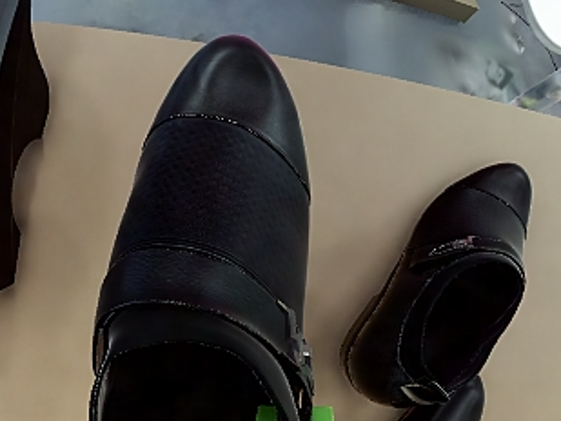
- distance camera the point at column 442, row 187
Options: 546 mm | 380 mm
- 380 mm
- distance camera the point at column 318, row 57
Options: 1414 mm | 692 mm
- 1414 mm
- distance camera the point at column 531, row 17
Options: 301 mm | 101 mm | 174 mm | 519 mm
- 519 mm
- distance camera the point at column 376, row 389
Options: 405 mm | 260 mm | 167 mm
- 260 mm
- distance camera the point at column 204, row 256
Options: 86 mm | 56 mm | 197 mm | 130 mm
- 130 mm
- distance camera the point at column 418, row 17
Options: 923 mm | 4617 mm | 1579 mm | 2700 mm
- 1579 mm
